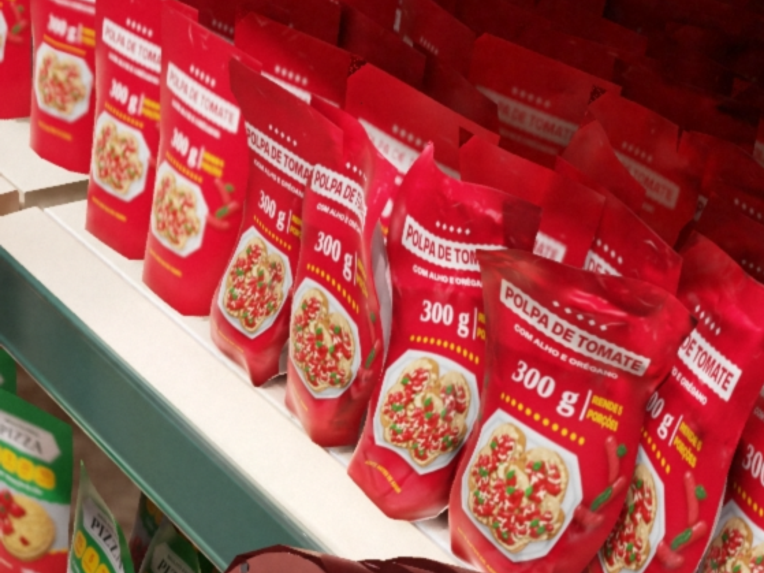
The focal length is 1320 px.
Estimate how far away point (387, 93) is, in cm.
73.9
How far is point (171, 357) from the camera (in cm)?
76.7
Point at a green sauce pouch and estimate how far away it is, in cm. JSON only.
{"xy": [101, 532], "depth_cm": 99.6}
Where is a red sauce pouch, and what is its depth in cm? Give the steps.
Pixel: (243, 282)
Opposite edges: (266, 381), (287, 90)
Span in the image = √((287 − 266)² + (381 − 90)²) = 292 px
Actual span ≈ 16.6 cm
Depth = focal length × actual span / span in the image = 1320 × 16.6 / 292 = 75.0 cm
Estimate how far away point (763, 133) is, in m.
0.800
